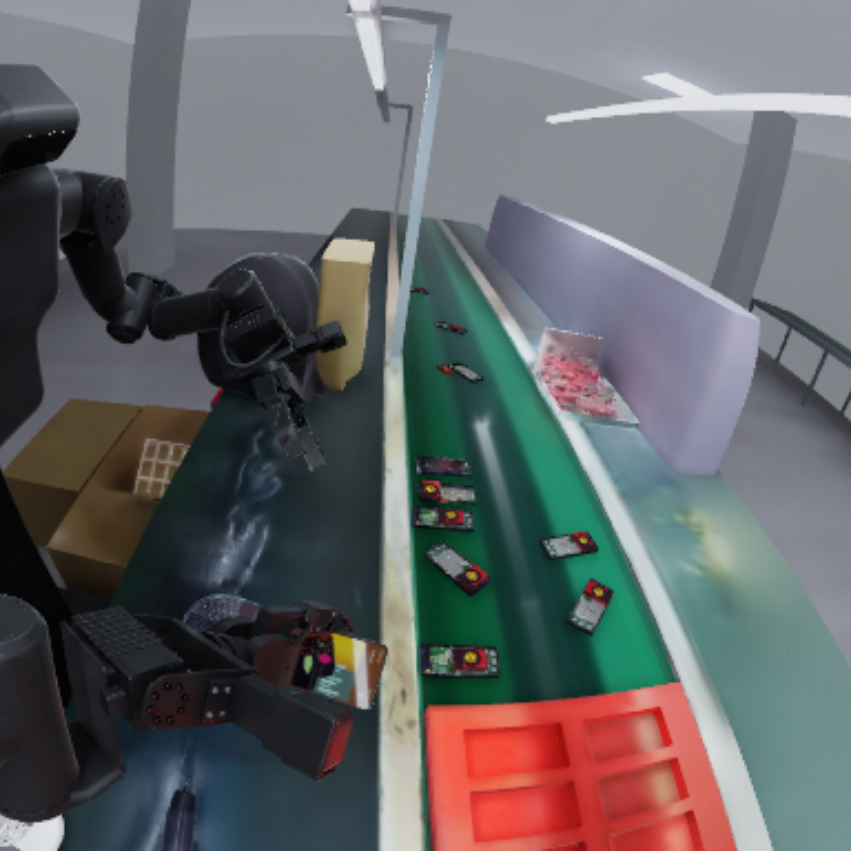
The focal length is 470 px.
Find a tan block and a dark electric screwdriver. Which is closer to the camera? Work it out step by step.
Tan block: at (351, 282), depth ≈ 96.9 cm
Dark electric screwdriver: at (182, 814), depth ≈ 32.6 cm
Depths: 32.6 < 96.9
Closer to the camera: dark electric screwdriver
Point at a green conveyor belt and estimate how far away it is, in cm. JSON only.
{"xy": [528, 470], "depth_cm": 100.3}
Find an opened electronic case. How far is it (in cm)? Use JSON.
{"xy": [592, 595], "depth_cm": 70.3}
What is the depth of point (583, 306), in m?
1.62
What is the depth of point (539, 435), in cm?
113.6
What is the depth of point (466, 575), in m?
0.72
